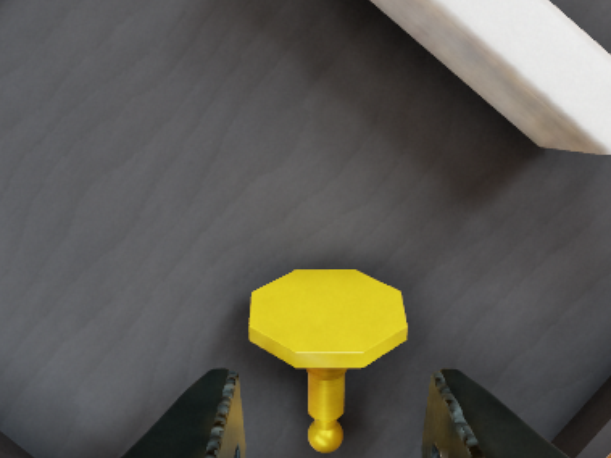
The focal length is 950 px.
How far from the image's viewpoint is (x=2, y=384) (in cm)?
16.2

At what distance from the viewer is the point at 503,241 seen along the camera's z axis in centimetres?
16.0

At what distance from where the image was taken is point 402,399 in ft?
0.534

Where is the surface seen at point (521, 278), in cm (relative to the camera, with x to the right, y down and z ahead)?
(3.6, 0.8, 16.0)

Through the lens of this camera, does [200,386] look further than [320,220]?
No

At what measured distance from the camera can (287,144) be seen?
0.157 meters

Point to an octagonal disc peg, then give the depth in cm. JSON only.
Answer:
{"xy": [315, 323], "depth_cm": 14.4}

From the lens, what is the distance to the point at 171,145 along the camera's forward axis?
15.7 centimetres

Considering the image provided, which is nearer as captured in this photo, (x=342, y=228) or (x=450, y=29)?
(x=450, y=29)

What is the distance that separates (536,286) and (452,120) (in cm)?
3.1

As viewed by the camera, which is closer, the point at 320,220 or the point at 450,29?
the point at 450,29

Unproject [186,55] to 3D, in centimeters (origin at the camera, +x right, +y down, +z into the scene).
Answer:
(-1.9, -2.8, 15.6)

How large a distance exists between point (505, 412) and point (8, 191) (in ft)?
0.291

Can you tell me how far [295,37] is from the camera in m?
0.155

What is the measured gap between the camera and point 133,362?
162 millimetres

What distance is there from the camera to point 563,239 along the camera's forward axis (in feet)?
0.524

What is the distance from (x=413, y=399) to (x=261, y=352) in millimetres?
27

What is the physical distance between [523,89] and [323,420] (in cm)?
6.3
